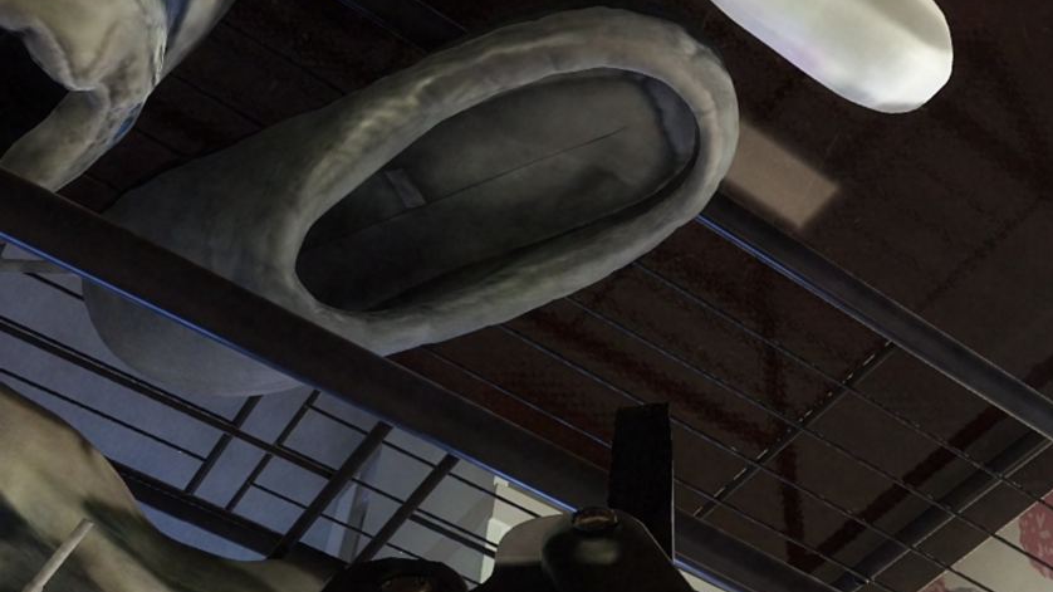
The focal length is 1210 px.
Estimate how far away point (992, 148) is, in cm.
60.8
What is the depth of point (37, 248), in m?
0.260
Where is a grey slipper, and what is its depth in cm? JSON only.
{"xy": [452, 216], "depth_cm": 43.4}
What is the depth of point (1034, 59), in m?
0.577
